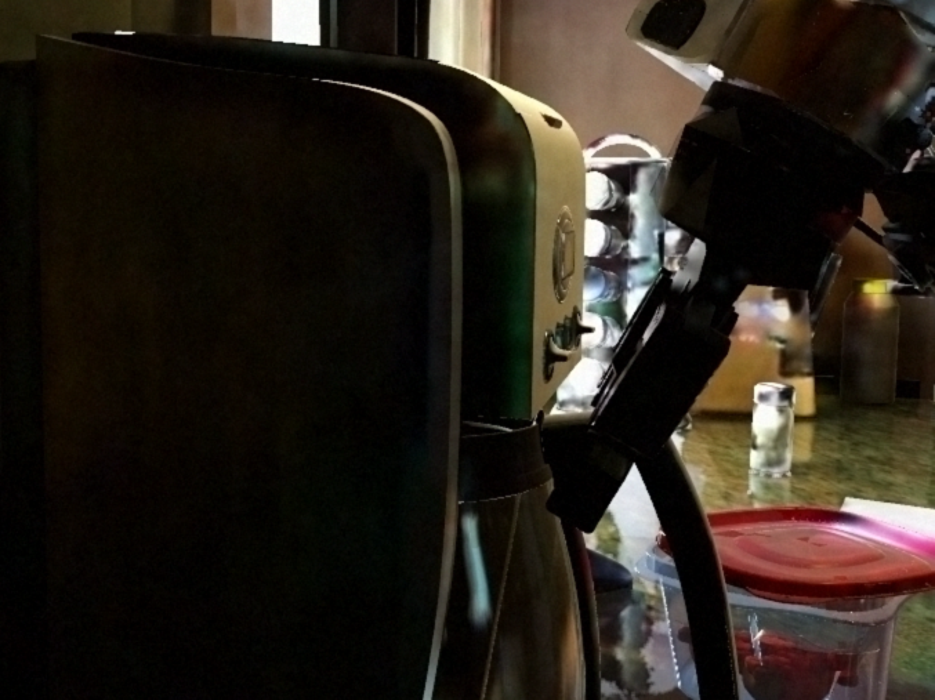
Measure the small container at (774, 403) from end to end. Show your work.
Real size ≈ 9.7 cm
Edges: (770, 473), (775, 382)
Size in pixels = sqrt((775 - 770)^2 + (473 - 382)^2) = 91 px
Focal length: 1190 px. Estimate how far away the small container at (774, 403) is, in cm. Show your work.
Depth = focal length * real size / size in pixels = 1190 * 9.7 / 91 = 126.8 cm
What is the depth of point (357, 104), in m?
0.407
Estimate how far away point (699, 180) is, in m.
0.459
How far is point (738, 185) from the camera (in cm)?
44.9
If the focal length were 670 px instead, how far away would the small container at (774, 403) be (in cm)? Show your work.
Depth = focal length * real size / size in pixels = 670 * 9.7 / 91 = 71.4 cm
